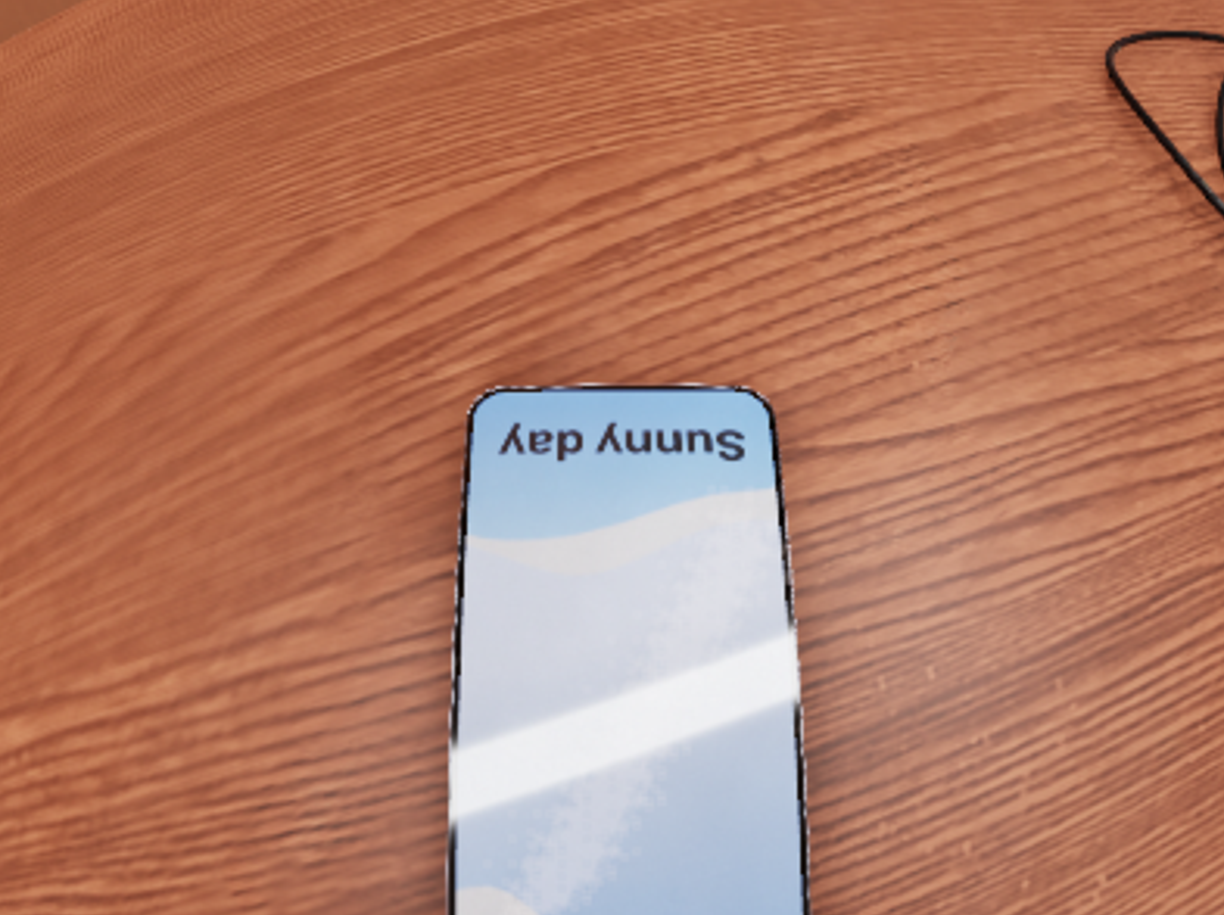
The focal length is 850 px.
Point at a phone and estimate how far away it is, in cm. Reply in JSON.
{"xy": [596, 577], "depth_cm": 18.9}
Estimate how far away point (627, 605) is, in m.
0.187
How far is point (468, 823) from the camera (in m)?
0.170
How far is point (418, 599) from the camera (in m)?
0.198
